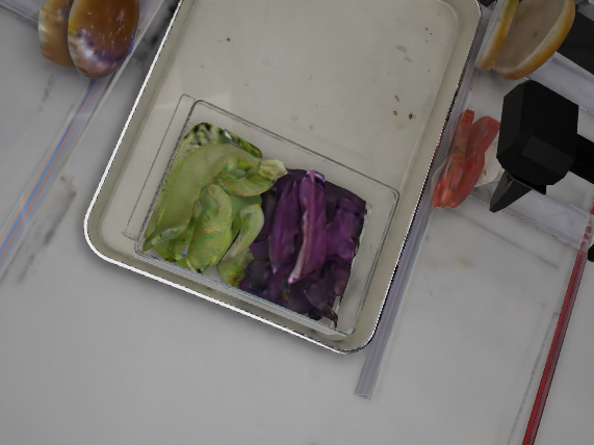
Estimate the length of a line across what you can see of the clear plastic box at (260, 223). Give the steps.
Real span ~ 13.7 cm
Opposite edges: (232, 296), (294, 141)
Apparent span = sqrt((294 - 232)**2 + (296 - 141)**2) = 167 px
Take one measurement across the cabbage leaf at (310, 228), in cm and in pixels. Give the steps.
Real span ~ 9.0 cm
Opposite edges: (304, 277), (318, 172)
Apparent span = sqrt((318 - 304)**2 + (277 - 172)**2) = 106 px
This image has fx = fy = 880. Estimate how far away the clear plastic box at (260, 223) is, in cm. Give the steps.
Distance = focal length * real span / apparent span = 880 * 13.7 / 167 = 72.2 cm
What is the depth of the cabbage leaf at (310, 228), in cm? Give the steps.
Distance = focal length * real span / apparent span = 880 * 9.0 / 106 = 74.7 cm
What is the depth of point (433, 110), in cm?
81.7
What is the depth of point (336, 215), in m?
0.750
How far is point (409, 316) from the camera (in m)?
0.786
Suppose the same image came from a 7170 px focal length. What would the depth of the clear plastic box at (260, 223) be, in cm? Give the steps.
Distance = focal length * real span / apparent span = 7170 * 13.7 / 167 = 588.2 cm
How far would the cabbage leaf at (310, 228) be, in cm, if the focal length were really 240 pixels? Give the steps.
Distance = focal length * real span / apparent span = 240 * 9.0 / 106 = 20.4 cm
